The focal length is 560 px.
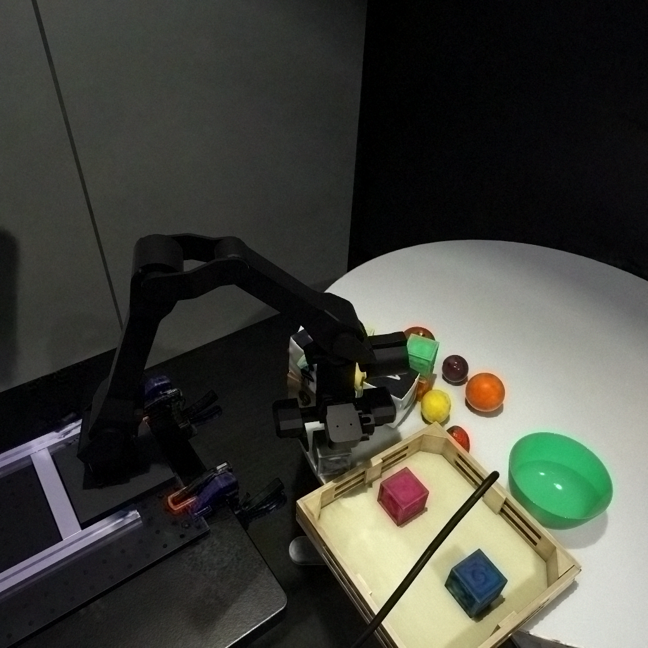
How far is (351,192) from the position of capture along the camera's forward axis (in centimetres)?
221.5

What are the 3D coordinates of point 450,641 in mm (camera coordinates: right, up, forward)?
(167, -420, 738)

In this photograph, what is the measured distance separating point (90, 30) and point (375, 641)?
1683mm

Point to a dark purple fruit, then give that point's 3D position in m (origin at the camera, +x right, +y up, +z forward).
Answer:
(454,369), at (0.250, -0.087, 1.066)

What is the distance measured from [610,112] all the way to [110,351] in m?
1.273

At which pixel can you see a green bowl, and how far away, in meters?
(561, 490), 0.915 meters

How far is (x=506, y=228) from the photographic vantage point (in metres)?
1.728

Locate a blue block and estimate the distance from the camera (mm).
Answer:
(478,573), 756 mm

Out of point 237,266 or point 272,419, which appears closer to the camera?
point 237,266

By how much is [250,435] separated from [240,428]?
47mm

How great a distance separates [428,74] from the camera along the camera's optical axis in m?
1.734

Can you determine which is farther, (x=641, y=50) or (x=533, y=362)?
(x=641, y=50)

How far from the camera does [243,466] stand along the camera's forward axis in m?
1.797

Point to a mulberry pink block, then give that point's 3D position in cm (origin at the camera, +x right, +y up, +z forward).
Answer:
[402,498], at (11.7, -26.2, 83.6)

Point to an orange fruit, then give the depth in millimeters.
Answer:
[492,396], 998 millimeters

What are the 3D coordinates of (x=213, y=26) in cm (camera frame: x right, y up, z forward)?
(-30.2, 81.4, 152.6)

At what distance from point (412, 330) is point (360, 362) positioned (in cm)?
36.8

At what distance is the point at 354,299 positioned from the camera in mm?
1280

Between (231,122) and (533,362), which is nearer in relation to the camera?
(533,362)

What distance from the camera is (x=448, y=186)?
1.850 meters

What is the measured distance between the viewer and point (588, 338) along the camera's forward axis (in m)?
1.212

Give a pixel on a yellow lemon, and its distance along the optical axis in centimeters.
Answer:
[431,407], 99.1 centimeters

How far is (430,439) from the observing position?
36.95 inches
